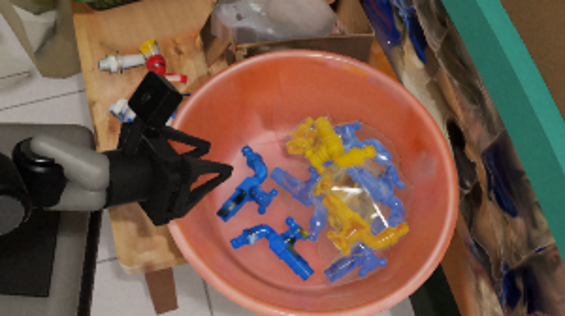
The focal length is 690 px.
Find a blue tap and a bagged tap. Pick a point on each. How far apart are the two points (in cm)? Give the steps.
Blue tap: at (285, 241), depth: about 87.8 cm
Bagged tap: at (338, 221), depth: about 84.3 cm
Gap in the image plane: about 6.7 cm
Depth gap = 87.8 - 84.3 = 3.5 cm
Distance = sqrt(gap in the image plane^2 + depth gap^2) = sqrt(6.7^2 + 3.5^2) = 7.6 cm
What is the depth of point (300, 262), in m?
0.874
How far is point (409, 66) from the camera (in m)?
0.925
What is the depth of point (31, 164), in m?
0.628
